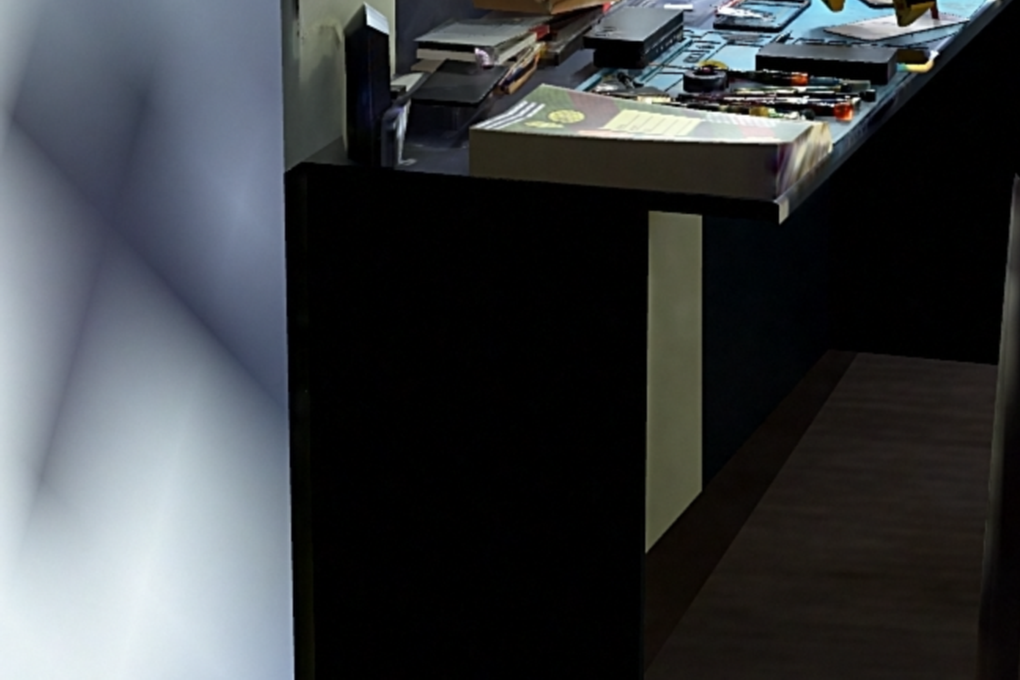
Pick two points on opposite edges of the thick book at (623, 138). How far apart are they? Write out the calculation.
Real span ≈ 32.9 cm
Edge pixels: (469, 127), (827, 154)
Apparent span = √((827 - 469)² + (154 - 127)²) = 359 px
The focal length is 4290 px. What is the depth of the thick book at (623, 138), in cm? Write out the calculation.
Distance = focal length × real span / apparent span = 4290 × 32.9 / 359 = 393.2 cm
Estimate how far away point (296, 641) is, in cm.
396.0
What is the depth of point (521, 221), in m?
3.853
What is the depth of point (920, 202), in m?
5.819
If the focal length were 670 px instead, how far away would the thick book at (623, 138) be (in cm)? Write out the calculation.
Distance = focal length × real span / apparent span = 670 × 32.9 / 359 = 61.4 cm
